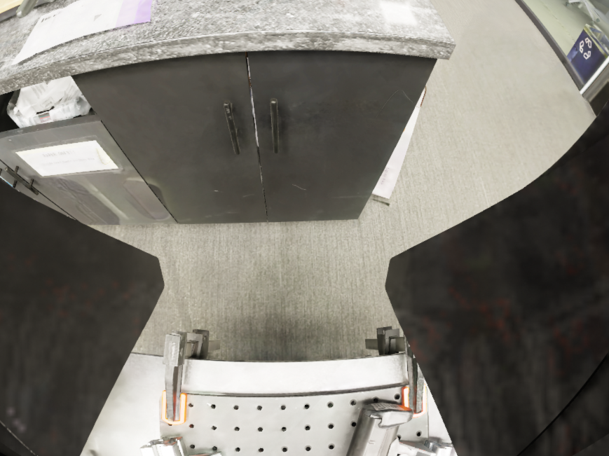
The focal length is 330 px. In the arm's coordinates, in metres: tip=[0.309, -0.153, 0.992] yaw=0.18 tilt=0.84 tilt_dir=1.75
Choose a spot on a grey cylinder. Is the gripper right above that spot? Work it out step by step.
Grey cylinder: pixel (384, 446)
Where the gripper would land: (284, 336)
Error right in the image ≈ 0.101 m
Error up in the image ≈ -0.137 m
Image right, in the arm's axes = (cos(yaw), sin(yaw)) = (cos(0.18), sin(0.18)) = (0.984, 0.179)
Image up, in the arm's axes = (-sin(yaw), cos(yaw)) = (-0.179, 0.984)
Move = error right * image right + error up * image up = 0.101 * (0.984, 0.179) + (-0.137) * (-0.179, 0.984) = (0.124, -0.117) m
New position = tip + move = (0.309, -0.153) + (0.124, -0.117) = (0.433, -0.270) m
Length of the move = sqrt(0.124^2 + (-0.117)^2) = 0.170 m
Lined up (within 0.02 m)? 0.170 >= 0.02, so no
